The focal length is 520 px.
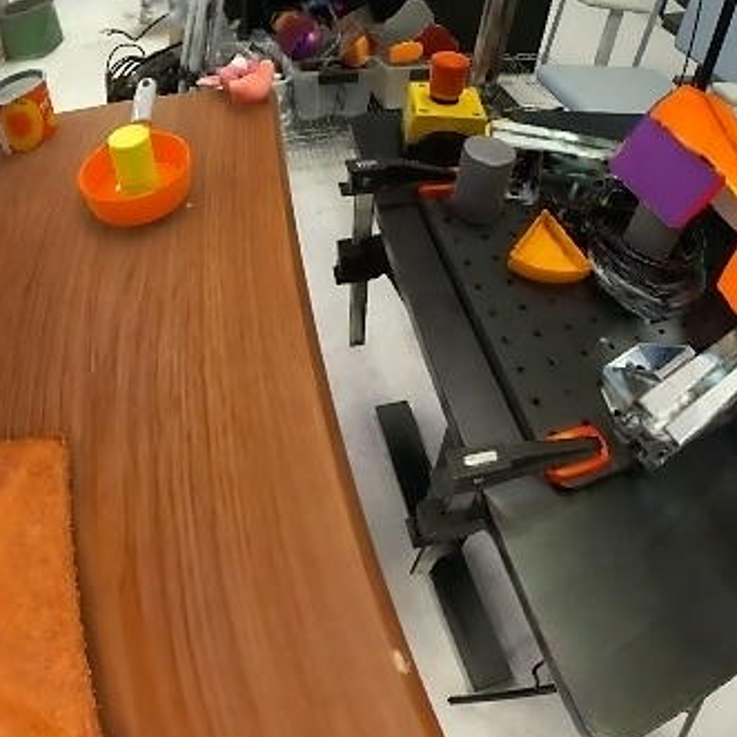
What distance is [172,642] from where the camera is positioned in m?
0.209

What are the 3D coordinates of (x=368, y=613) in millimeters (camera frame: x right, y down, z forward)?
(-4, 111, 222)

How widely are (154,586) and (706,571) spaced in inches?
11.97

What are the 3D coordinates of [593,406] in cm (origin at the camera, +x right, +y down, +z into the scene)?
(14.5, 2.9, 32.2)

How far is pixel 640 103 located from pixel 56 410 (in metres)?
1.341

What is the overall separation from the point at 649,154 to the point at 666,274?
127mm

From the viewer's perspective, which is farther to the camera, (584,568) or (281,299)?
(281,299)

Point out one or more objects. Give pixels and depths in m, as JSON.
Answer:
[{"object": "clamp", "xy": [470, 464], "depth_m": 0.262}]

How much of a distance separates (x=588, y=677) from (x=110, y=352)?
32.0 centimetres

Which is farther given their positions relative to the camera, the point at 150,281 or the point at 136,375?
the point at 150,281

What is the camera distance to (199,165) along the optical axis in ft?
1.281

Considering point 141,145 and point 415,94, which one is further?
point 415,94

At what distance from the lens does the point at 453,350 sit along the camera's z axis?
0.357 meters

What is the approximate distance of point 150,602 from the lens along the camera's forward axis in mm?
218

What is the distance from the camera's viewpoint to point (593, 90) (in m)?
1.069

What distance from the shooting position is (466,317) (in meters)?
0.374

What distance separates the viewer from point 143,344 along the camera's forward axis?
0.296 meters

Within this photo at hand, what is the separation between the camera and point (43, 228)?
34.5cm
